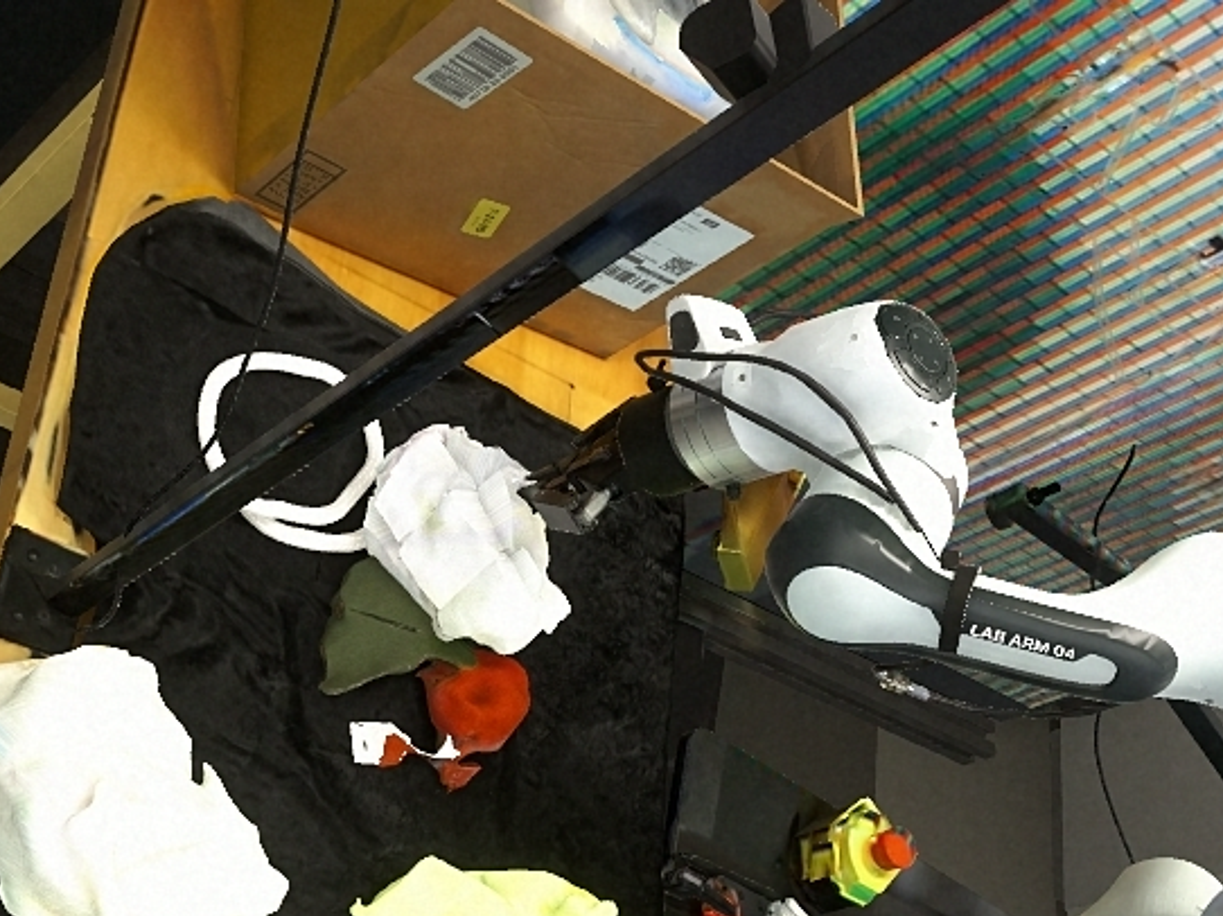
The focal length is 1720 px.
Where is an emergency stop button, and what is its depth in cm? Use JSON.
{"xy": [849, 844], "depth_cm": 167.6}
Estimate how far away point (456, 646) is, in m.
1.311
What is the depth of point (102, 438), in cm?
119.9
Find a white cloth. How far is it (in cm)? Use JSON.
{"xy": [488, 551], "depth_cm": 126.1}
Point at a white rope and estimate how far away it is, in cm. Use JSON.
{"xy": [260, 508], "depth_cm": 125.0}
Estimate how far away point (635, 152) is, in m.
1.328
